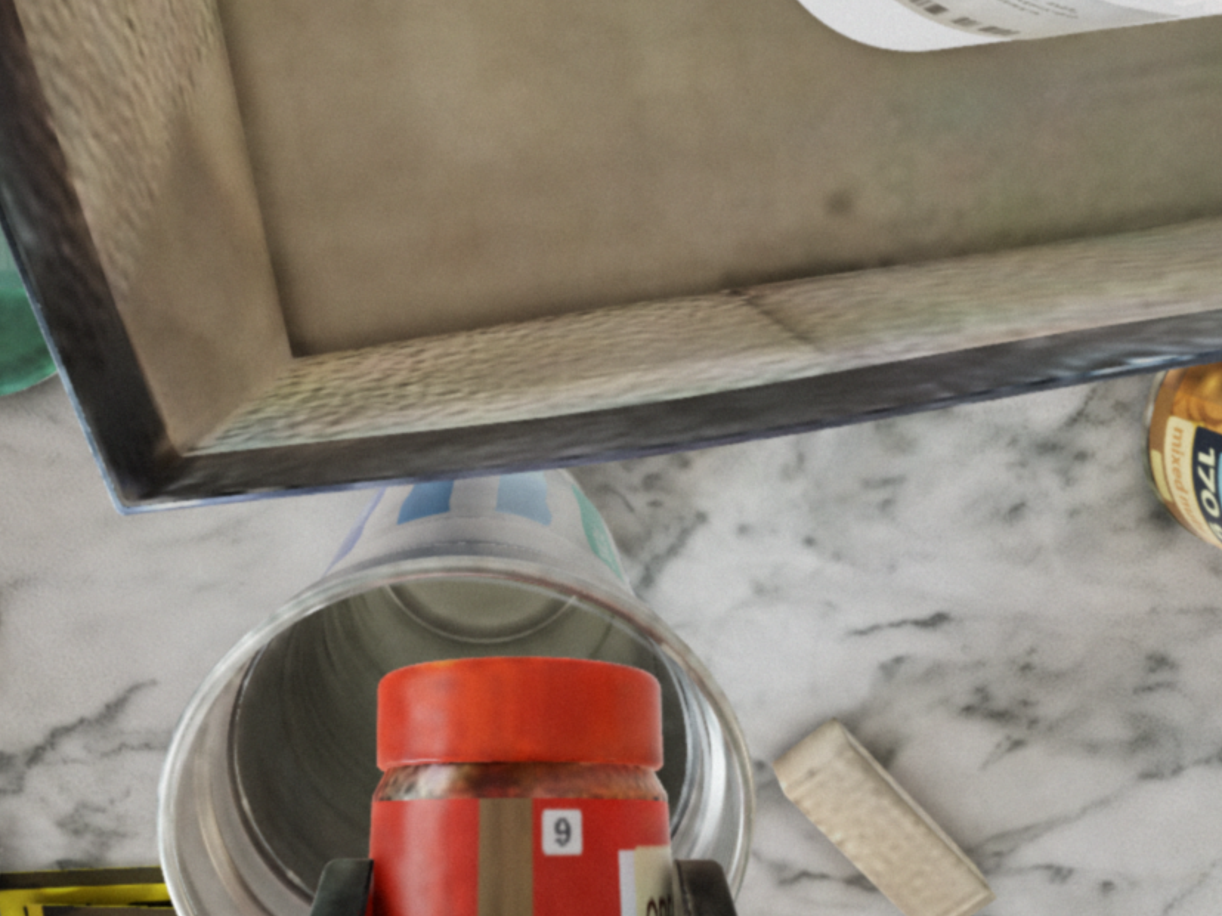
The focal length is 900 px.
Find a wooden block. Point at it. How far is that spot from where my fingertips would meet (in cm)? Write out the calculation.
Where the fingertips would meet: at (521, 898), depth ~ 13.0 cm
Wooden block: at (842, 786), depth ~ 26.9 cm
Ahead = object depth - fingertip depth = 26.9 - 13.0 = 13.9 cm
Right of the fingertips ~ 9.6 cm
Down from the fingertips ~ 3.9 cm
Straight-line distance = sqrt(ahead**2 + right**2 + down**2) = sqrt(13.9**2 + 9.6**2 + 3.9**2) = 17.3 cm
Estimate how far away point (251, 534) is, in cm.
26.2
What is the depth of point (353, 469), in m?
0.14
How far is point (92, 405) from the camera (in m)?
0.13
